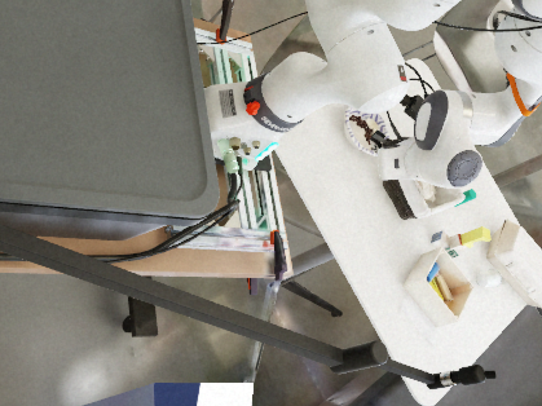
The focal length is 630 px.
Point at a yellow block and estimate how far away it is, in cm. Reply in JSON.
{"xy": [484, 234], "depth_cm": 151.7}
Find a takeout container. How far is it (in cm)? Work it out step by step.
Position in the image: (529, 261)
Edges: (506, 281), (541, 250)
Size in pixels = √((541 − 506)² + (281 − 250)²) = 47 px
True size ≈ 13.3 cm
Depth = focal length × true size ÷ size in pixels = 630 × 13.3 ÷ 47 = 178.3 cm
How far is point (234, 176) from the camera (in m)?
1.207
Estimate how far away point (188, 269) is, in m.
1.190
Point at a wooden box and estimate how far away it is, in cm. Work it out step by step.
Position in the image: (459, 282)
Edges: (417, 261), (461, 314)
Size in pixels = √((461 − 417)² + (314 − 261)²) = 69 px
True size ≈ 15.9 cm
Depth = focal length × true size ÷ size in pixels = 630 × 15.9 ÷ 69 = 145.2 cm
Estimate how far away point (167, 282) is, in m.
2.008
